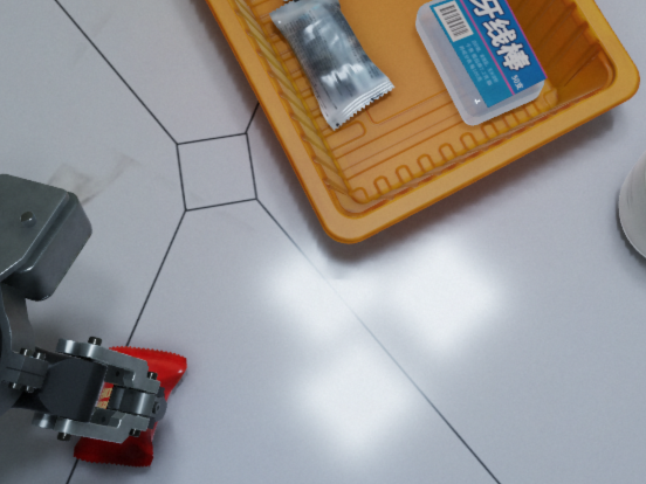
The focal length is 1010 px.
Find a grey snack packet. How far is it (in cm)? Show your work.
Position in the image: (359, 81)
Opposite edges: (303, 70), (356, 37)
Size in the image = sqrt((356 - 303)^2 + (70 - 37)^2) = 62 px
Actual size ≈ 3.9 cm
Distance from the camera = focal length * actual size / size in the image = 1010 * 3.9 / 62 = 63.5 cm
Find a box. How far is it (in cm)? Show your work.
Position in the image: (458, 36)
Opposite edges: (438, 72), (521, 30)
Size in the image = sqrt((521 - 438)^2 + (72 - 30)^2) = 93 px
Actual size ≈ 5.8 cm
Distance from the camera = focal length * actual size / size in the image = 1010 * 5.8 / 93 = 63.0 cm
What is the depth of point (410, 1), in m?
0.66
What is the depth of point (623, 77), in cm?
59.0
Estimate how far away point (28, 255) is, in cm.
40.2
